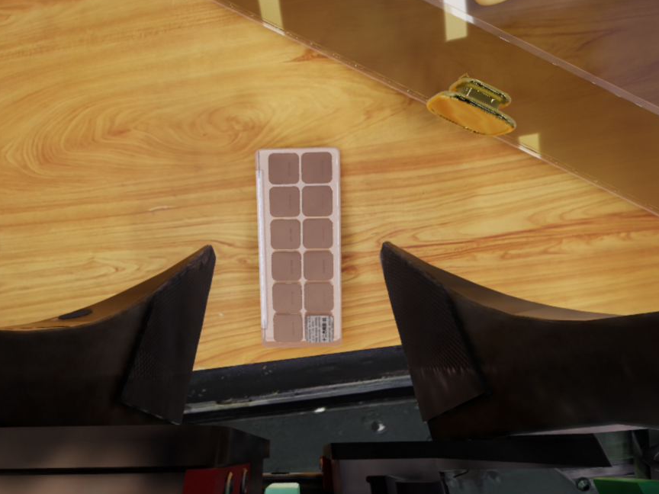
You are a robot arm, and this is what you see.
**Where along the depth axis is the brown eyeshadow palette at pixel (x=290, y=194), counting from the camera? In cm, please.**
Close to 18.1 centimeters.

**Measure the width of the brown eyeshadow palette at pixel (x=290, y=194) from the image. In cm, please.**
About 5.2 centimeters across.

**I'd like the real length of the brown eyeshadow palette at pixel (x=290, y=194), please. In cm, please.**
About 12.8 centimeters, I think.

